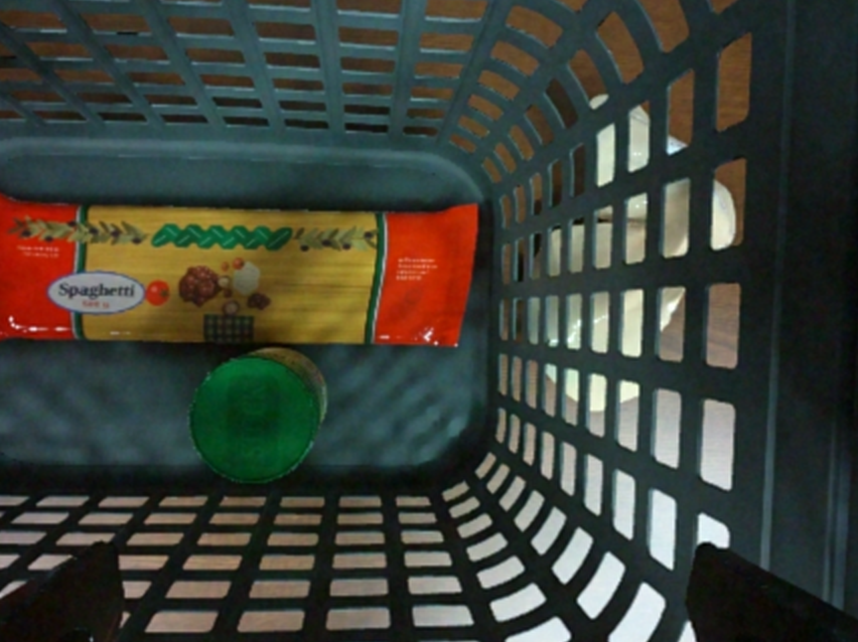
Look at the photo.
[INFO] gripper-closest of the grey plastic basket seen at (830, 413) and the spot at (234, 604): grey plastic basket seen at (830, 413)
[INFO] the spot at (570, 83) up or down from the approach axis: up
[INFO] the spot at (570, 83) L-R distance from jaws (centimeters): right: 7
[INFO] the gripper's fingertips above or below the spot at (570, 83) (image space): below
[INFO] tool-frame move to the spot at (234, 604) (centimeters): left: 7, down: 12 and forward: 10
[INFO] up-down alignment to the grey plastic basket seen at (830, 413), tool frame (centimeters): up: 1
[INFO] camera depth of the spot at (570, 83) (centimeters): 23
